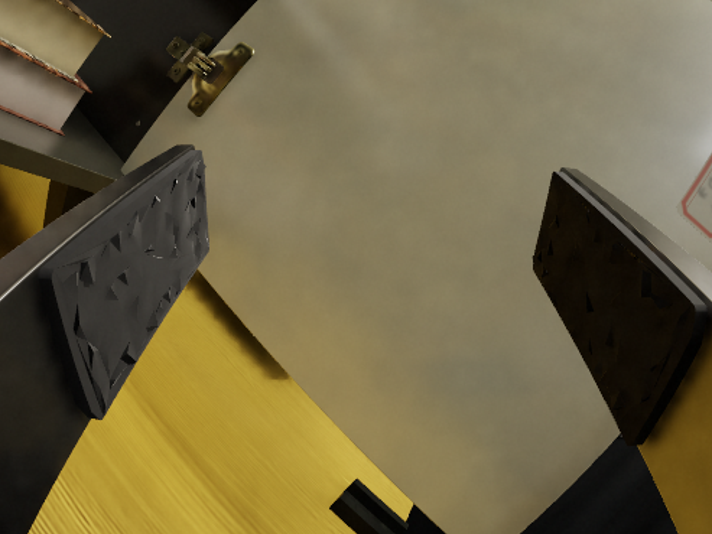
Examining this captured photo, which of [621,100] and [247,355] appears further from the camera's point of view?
[247,355]

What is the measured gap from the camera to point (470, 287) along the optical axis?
0.23 meters

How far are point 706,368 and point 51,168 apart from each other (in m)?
0.33

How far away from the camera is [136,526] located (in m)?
0.24

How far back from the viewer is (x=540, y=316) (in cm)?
22.1

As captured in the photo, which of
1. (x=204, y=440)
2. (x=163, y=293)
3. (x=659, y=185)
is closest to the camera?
(x=163, y=293)

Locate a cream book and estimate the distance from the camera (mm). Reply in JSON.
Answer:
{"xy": [2, 0], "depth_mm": 200}

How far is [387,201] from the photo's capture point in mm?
257

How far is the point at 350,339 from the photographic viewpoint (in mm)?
252

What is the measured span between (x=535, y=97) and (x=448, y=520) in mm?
231

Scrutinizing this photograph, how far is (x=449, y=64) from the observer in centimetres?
25.8

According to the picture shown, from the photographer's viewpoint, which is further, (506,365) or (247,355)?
(247,355)

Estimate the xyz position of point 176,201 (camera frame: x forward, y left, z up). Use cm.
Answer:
(7.7, 3.1, 1.1)

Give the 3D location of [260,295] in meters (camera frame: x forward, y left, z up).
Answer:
(0.275, 0.056, -0.016)

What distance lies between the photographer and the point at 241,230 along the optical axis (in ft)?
0.94

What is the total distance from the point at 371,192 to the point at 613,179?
131 mm

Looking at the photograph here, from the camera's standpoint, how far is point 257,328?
0.27 metres

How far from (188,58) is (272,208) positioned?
0.15 metres
